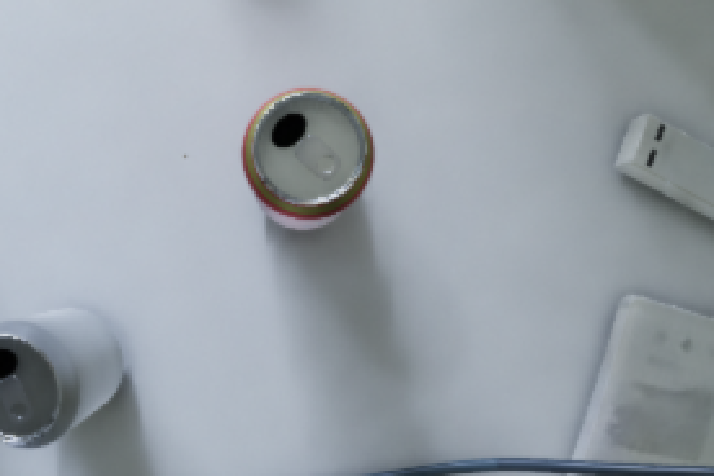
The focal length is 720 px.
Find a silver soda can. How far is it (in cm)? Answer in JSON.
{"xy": [78, 353], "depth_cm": 32.4}
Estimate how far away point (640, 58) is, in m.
0.510
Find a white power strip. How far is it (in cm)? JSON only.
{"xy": [697, 172], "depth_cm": 47.2}
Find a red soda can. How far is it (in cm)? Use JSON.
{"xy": [303, 153], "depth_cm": 33.5}
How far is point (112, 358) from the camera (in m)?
0.380
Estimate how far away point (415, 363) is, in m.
0.444
